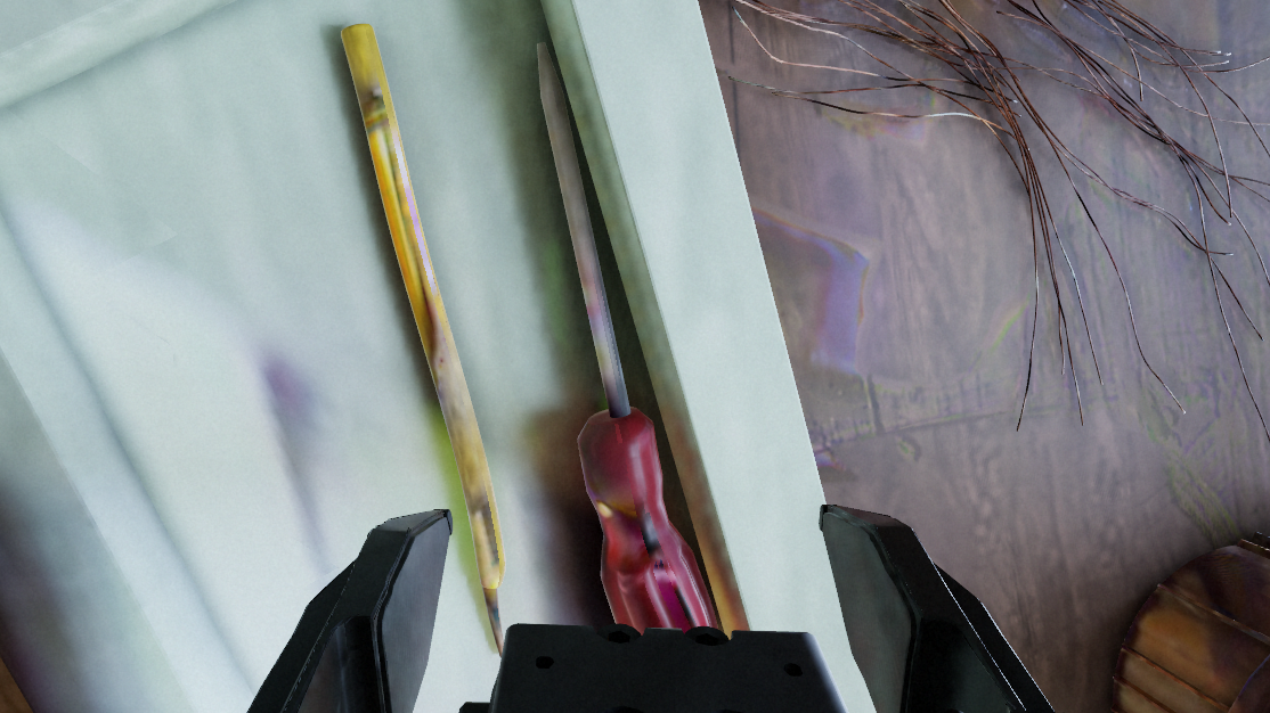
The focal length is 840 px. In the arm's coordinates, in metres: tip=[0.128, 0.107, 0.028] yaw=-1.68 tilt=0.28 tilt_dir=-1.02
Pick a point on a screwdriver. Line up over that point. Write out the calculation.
Screwdriver: pixel (648, 559)
Spot straight below the gripper: (597, 466)
Error right in the picture ≈ 0.013 m
Error up in the picture ≈ -0.025 m
Picture right, in the arm's axes = (cos(yaw), sin(yaw)) = (cos(-1.68), sin(-1.68)) = (-0.109, -0.994)
Picture up, in the arm's axes = (-sin(yaw), cos(yaw)) = (0.994, -0.109)
Move = error right × picture right + error up × picture up = 0.013 × (-0.109, -0.994) + (-0.025) × (0.994, -0.109) = (-0.026, -0.010) m
Goal = tip + move = (0.128, 0.107) + (-0.026, -0.010) = (0.102, 0.097) m
Distance to move = √((-0.026)² + (-0.010)²) = 0.028 m
Lined up to begin with (within 0.02 m)? 0.028 ≥ 0.02, so no
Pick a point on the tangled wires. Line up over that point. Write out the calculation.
Tangled wires: pixel (1159, 43)
Spot straight below the gripper: (597, 466)
Error right in the picture ≈ 0.217 m
Error up in the picture ≈ 0.122 m
Picture right, in the arm's axes = (cos(yaw), sin(yaw)) = (cos(-1.68), sin(-1.68)) = (-0.109, -0.994)
Picture up, in the arm's axes = (-sin(yaw), cos(yaw)) = (0.994, -0.109)
Move = error right × picture right + error up × picture up = 0.217 × (-0.109, -0.994) + 0.122 × (0.994, -0.109) = (0.098, -0.229) m
Goal = tip + move = (0.128, 0.107) + (0.098, -0.229) = (0.226, -0.122) m
Distance to move = √(0.098² + (-0.229)²) = 0.249 m
Lined up to begin with (within 0.02 m)? 0.249 ≥ 0.02, so no
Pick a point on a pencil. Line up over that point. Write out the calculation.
Pencil: pixel (369, 54)
Spot straight below the gripper: (597, 466)
Error right in the picture ≈ -0.052 m
Error up in the picture ≈ 0.100 m
Picture right, in the arm's axes = (cos(yaw), sin(yaw)) = (cos(-1.68), sin(-1.68)) = (-0.109, -0.994)
Picture up, in the arm's axes = (-sin(yaw), cos(yaw)) = (0.994, -0.109)
Move = error right × picture right + error up × picture up = -0.052 × (-0.109, -0.994) + 0.100 × (0.994, -0.109) = (0.105, 0.041) m
Goal = tip + move = (0.128, 0.107) + (0.105, 0.041) = (0.233, 0.148) m
Distance to move = √(0.105² + 0.041²) = 0.113 m
Lined up to begin with (within 0.02 m)? 0.113 ≥ 0.02, so no
